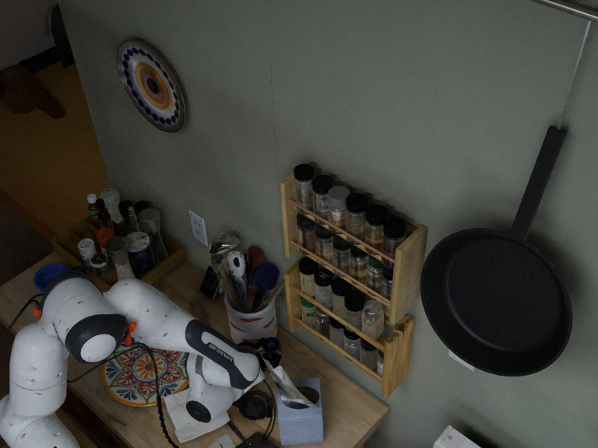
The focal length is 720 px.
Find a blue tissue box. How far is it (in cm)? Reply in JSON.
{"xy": [305, 419], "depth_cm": 179.8}
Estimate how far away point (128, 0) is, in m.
1.75
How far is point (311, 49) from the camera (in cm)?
138.8
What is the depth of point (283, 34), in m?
1.42
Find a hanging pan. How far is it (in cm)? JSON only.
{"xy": [487, 280], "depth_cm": 127.5}
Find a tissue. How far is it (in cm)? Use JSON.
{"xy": [291, 390], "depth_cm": 168.1}
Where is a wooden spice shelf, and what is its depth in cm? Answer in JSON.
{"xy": [403, 257], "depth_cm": 140.8}
